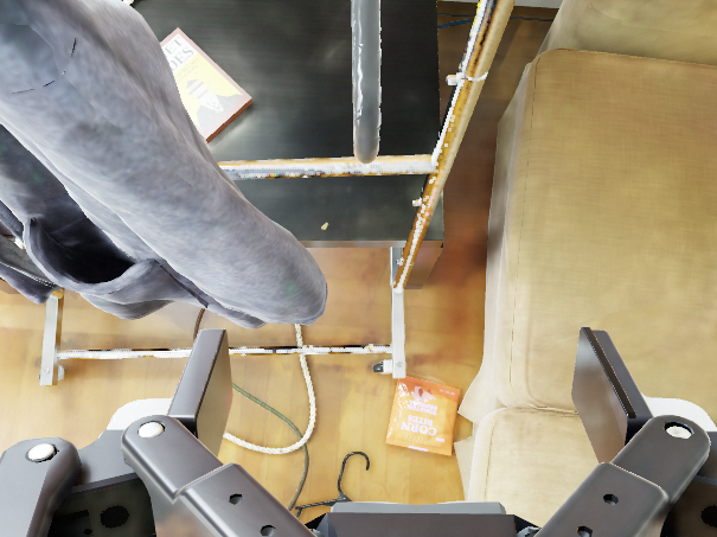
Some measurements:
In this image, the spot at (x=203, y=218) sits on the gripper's left.
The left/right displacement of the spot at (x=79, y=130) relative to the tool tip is 14.4 centimeters to the left.
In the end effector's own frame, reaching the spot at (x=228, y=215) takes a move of 10.0 centimeters to the left, 8.0 centimeters down and 28.4 centimeters forward.
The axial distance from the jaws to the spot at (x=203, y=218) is 27.4 centimeters.
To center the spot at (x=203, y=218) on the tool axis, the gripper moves 11.4 centimeters to the left and 7.8 centimeters down.
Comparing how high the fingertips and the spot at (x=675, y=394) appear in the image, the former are higher.
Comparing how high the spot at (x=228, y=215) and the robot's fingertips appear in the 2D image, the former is higher.
